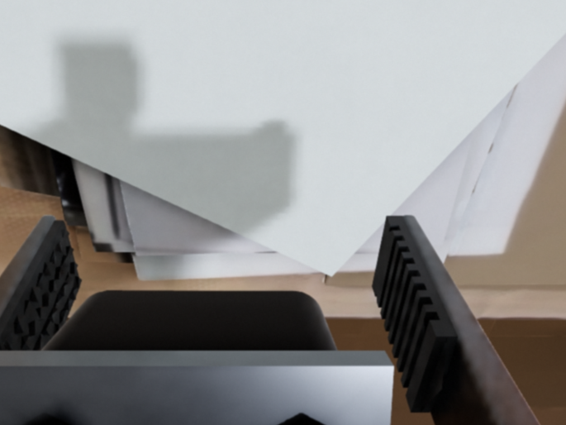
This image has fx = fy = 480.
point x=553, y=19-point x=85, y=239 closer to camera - point x=553, y=19
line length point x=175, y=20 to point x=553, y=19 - 14.2 centimetres
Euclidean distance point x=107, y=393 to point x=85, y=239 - 27.6 centimetres
